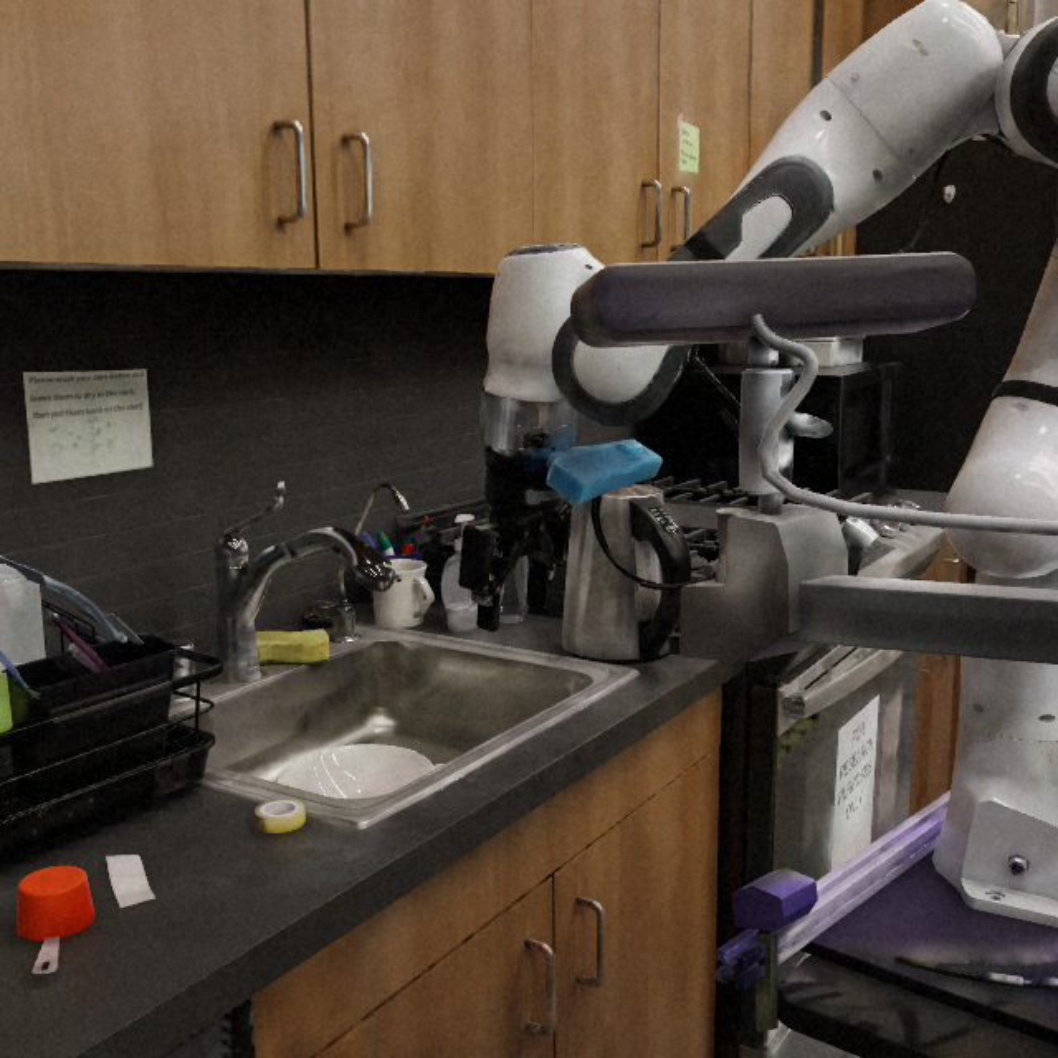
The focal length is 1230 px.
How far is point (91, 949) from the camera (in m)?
0.91
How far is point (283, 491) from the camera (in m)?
1.48
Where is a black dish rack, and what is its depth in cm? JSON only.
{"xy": [129, 792], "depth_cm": 112.0}
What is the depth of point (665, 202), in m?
2.06
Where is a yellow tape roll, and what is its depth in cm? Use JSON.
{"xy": [288, 815], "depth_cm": 110.5}
